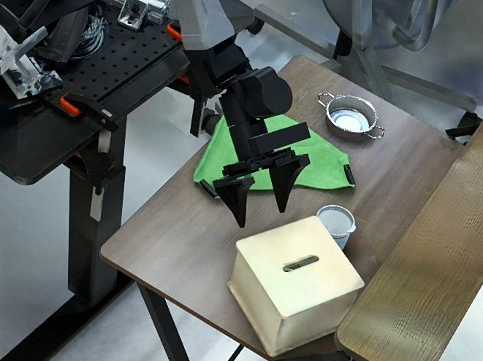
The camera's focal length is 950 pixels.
Edge to edge, the wooden box spans about 18 cm.
Measured from the camera, the silver pot at pixel (x=351, y=126) is 179 cm away.
